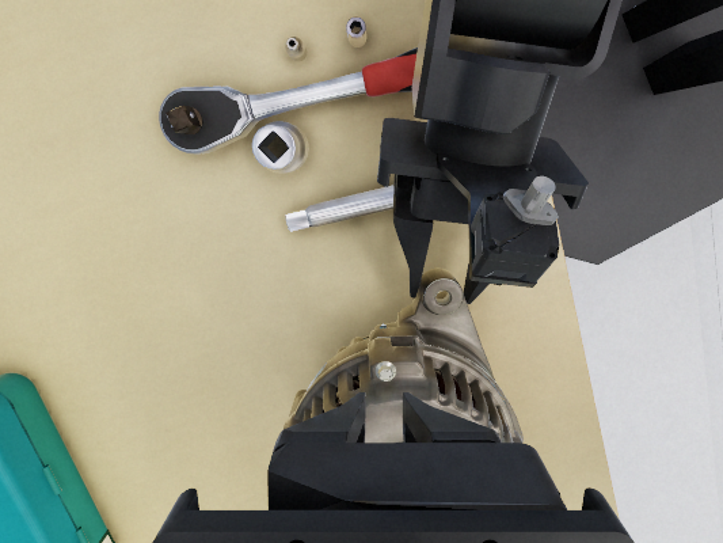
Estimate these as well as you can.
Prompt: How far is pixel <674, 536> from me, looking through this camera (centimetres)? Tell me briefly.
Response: In camera coordinates, pixel <674, 536> has a depth of 127.8 cm.

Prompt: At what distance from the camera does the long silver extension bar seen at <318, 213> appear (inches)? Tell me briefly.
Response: The depth of the long silver extension bar seen at <318, 213> is 12.2 in.

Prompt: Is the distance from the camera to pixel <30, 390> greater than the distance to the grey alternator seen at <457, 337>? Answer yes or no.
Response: Yes.

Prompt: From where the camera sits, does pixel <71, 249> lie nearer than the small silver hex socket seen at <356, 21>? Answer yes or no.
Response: No.

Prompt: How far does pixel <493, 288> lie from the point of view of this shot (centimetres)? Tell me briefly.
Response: Along the camera's viewing axis, pixel <493, 288> is 33.7 cm out.

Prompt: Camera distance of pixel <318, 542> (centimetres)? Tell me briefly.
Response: From the lens, pixel <318, 542> is about 9.4 cm away.

